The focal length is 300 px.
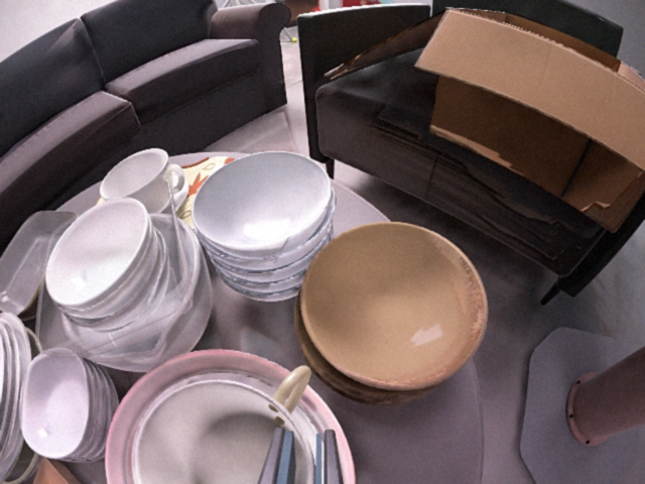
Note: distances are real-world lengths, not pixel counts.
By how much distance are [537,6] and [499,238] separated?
90.0 centimetres

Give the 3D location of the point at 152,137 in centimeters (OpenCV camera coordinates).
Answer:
(-72.0, -44.2, 106.6)

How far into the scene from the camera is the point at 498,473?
1.472 ft

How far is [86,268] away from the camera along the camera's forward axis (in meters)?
0.208

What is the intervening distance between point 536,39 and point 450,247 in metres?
0.352

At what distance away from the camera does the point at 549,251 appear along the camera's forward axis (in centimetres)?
51.8

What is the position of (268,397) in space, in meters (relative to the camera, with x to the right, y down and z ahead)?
(-0.020, 0.057, 0.097)

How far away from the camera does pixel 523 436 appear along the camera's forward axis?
47.8cm

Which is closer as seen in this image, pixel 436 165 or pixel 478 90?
pixel 478 90

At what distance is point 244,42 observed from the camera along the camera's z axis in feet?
3.697

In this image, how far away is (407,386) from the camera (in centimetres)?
15.4

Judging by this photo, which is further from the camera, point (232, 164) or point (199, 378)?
point (232, 164)

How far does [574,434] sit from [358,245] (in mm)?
786

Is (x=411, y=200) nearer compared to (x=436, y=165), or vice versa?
(x=436, y=165)

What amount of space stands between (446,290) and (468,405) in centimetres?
11.1

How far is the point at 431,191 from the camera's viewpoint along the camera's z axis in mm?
664

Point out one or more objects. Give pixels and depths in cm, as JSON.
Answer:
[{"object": "cardboard box", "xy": [535, 81], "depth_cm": 26.4}, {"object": "small dish", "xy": [46, 420], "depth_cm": 15.5}, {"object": "tan bowl", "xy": [411, 311], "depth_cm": 22.3}]

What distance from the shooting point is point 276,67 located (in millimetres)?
1374
